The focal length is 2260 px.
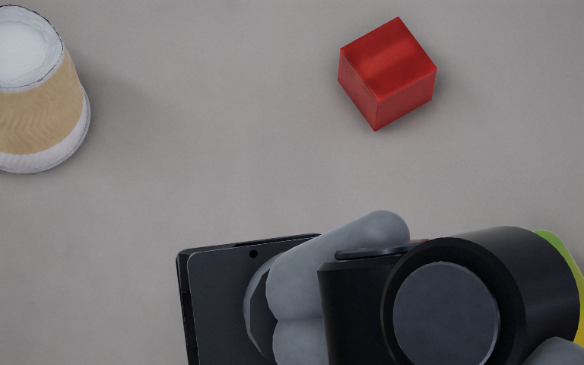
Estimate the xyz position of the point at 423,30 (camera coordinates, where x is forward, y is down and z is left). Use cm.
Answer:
(130.4, -8.8, -7.6)

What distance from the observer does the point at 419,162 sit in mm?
1268

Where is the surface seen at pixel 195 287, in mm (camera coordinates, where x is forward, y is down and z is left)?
(1044, 48, 44)

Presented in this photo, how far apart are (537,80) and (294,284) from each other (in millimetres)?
361

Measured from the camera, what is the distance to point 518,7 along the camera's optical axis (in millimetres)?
1312

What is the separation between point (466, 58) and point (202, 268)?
1.016 feet

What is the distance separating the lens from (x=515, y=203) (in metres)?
1.259

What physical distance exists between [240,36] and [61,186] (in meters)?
0.137

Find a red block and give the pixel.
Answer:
(390, 52)

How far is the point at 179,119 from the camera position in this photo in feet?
4.188

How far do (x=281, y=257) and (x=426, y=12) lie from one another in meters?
0.354

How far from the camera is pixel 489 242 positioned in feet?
2.889

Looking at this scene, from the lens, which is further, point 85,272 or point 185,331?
point 85,272

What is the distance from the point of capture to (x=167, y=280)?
1235 mm

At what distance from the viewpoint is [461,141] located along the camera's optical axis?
127.4 centimetres

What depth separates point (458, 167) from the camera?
1267mm

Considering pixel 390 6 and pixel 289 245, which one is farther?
pixel 390 6

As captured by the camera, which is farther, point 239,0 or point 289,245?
point 239,0
